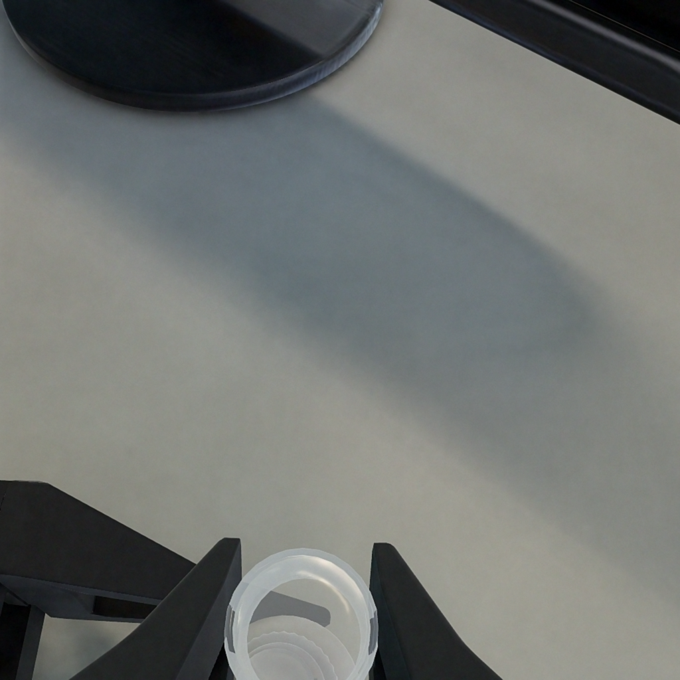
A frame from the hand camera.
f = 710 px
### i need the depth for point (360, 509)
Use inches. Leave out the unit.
10.1

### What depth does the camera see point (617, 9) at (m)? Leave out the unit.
0.219

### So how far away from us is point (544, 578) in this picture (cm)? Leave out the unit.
24.7

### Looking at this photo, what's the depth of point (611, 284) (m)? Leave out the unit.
0.307

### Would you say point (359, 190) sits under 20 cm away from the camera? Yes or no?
no

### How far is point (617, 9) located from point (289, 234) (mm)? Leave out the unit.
153

